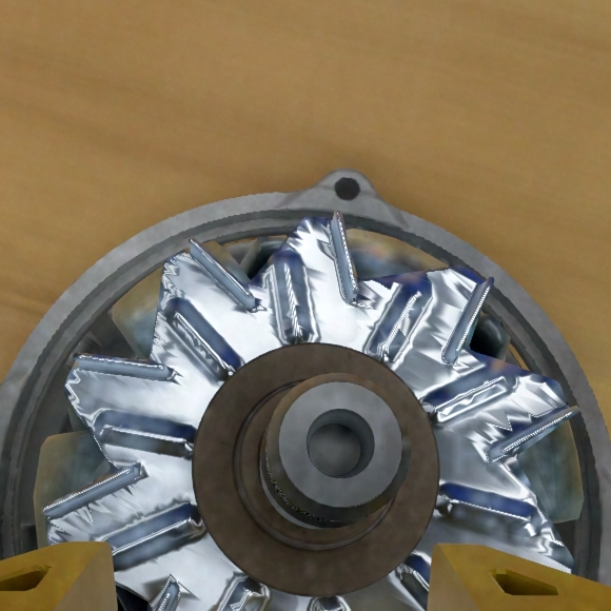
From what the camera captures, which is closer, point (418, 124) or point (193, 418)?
point (193, 418)

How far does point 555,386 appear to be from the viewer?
0.130 meters

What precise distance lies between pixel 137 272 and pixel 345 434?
0.103m

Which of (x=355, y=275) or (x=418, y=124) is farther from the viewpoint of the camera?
(x=418, y=124)

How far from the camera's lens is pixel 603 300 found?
0.218m

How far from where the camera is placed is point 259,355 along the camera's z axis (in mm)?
126

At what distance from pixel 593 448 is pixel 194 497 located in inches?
3.68

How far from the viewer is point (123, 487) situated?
122 millimetres

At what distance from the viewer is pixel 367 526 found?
0.114 meters

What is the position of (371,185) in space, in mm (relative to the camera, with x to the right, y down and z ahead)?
(15, -28, 187)

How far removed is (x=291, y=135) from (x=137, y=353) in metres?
0.097

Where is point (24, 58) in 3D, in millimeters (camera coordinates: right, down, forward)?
(-78, -69, 217)

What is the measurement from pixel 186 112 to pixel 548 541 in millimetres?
146

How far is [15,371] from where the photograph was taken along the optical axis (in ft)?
0.559

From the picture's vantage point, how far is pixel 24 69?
217 millimetres

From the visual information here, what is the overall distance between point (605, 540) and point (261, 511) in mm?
88

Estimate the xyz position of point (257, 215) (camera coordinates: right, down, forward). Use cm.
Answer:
(-1.1, -2.1, 18.6)

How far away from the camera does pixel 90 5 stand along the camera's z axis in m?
0.214

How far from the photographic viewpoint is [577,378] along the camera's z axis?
0.177 m

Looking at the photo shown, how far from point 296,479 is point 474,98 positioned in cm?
15.6

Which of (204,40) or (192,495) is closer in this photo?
(192,495)
